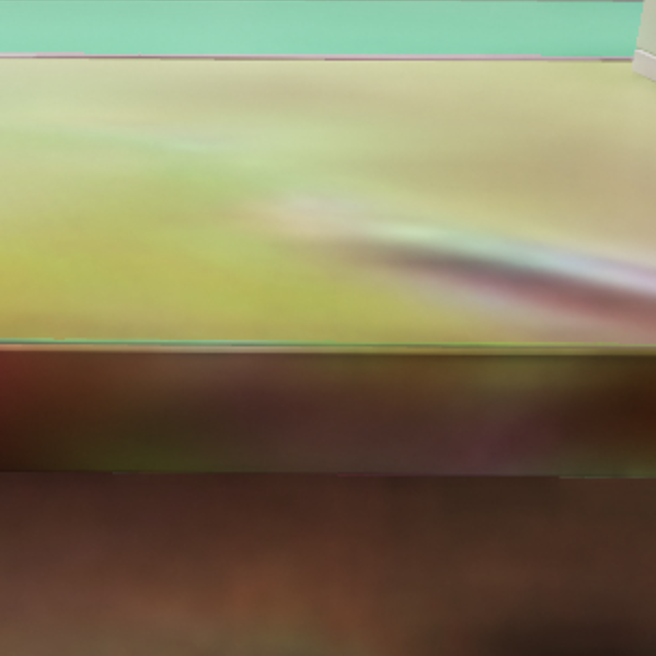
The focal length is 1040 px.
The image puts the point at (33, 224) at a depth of 12.5 inches.
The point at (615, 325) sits 10.2 inches from the camera.
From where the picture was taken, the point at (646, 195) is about 14.7 inches away.
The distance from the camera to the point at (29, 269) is 11.0 inches.
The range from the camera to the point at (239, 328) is 9.7 inches.
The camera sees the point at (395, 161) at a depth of 16.1 inches.
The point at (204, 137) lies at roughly 17.2 inches from the camera.
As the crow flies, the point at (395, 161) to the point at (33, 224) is 5.9 inches.
